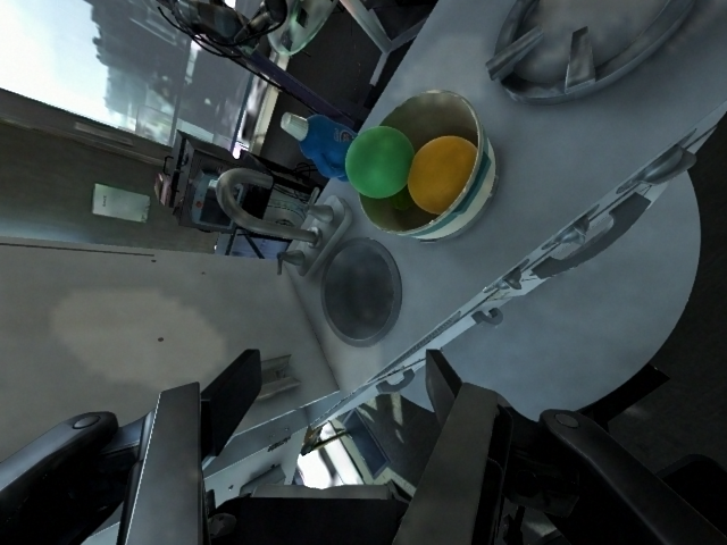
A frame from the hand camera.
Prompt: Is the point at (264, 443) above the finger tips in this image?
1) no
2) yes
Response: 1

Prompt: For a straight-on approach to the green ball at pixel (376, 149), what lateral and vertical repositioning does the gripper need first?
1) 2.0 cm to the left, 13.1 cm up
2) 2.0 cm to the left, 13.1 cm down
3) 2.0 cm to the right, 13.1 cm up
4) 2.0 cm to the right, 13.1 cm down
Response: 3

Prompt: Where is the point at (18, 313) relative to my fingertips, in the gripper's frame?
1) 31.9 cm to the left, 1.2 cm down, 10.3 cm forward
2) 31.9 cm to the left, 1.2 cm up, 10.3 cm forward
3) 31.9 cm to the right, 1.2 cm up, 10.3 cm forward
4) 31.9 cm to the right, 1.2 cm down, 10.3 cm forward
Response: 1

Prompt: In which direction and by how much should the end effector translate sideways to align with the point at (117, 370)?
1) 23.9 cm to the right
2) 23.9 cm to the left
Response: 2

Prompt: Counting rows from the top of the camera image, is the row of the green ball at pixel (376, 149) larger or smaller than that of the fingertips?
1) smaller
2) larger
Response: 1

